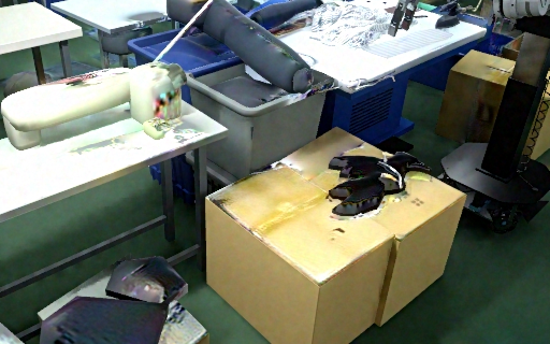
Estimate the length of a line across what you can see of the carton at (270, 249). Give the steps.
Physical size ≈ 81.9 cm
Opposite edges: (205, 208), (375, 315)
Apparent size = √((375 - 205)² + (315 - 208)²) = 201 px
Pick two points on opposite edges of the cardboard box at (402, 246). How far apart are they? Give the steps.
Physical size ≈ 68.8 cm
Opposite edges: (378, 325), (425, 173)
Apparent size = √((425 - 378)² + (325 - 173)²) = 159 px
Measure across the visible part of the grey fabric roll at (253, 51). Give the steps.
Physical size ≈ 16.9 cm
Opposite edges: (245, 63), (268, 32)
Apparent size = √((268 - 245)² + (63 - 32)²) = 39 px
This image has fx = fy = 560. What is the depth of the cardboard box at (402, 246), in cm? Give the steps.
Distance from the camera = focal length × physical size / apparent size = 560 × 68.8 / 159 = 242.3 cm
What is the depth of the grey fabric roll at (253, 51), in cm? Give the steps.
Distance from the camera = focal length × physical size / apparent size = 560 × 16.9 / 39 = 242.7 cm
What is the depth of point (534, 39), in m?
2.487
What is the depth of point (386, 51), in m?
2.816
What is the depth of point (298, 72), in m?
2.244
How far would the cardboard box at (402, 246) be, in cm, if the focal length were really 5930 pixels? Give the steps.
Distance from the camera = focal length × physical size / apparent size = 5930 × 68.8 / 159 = 2565.9 cm
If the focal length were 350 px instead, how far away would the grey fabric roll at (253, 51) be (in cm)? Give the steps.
Distance from the camera = focal length × physical size / apparent size = 350 × 16.9 / 39 = 151.7 cm
